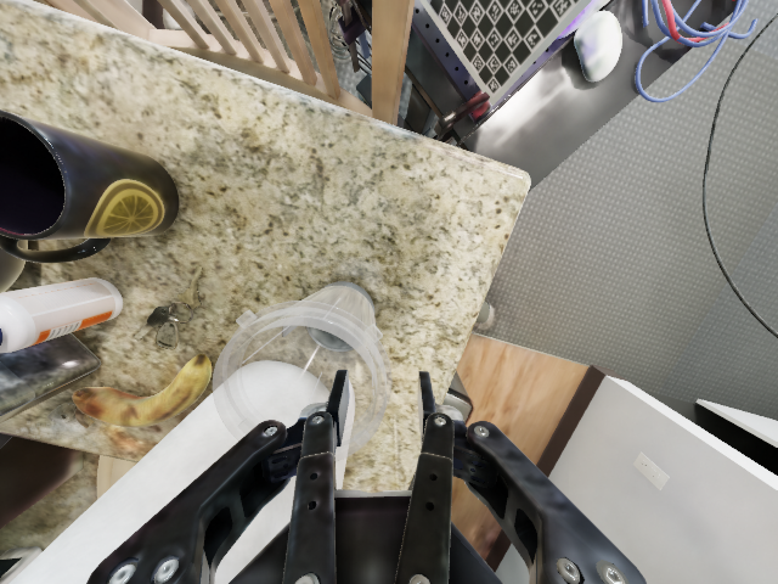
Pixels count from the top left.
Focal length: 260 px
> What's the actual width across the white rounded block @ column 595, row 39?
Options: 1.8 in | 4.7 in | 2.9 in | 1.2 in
2.9 in
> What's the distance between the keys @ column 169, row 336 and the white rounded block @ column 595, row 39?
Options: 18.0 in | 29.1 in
29.1 in
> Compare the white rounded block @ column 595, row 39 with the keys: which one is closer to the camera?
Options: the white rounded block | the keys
the keys
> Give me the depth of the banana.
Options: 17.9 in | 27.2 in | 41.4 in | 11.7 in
11.7 in
